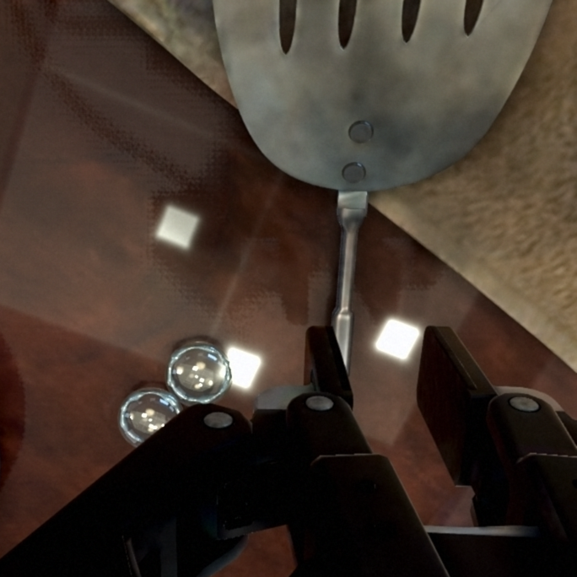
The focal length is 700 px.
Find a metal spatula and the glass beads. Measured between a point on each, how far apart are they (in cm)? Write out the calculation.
Metal spatula: at (363, 134), depth ≈ 16.4 cm
Glass beads: at (207, 380), depth ≈ 18.9 cm
Offset in the image plane ≈ 7.1 cm
Depth offset = 18.9 − 16.4 = 2.5 cm
Straight-line distance = √(offset in the image plane² + depth offset²) = √(7.1² + 2.5²) = 7.5 cm
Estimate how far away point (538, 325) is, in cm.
19.3
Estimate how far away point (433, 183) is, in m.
0.177
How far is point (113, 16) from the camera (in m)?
0.164
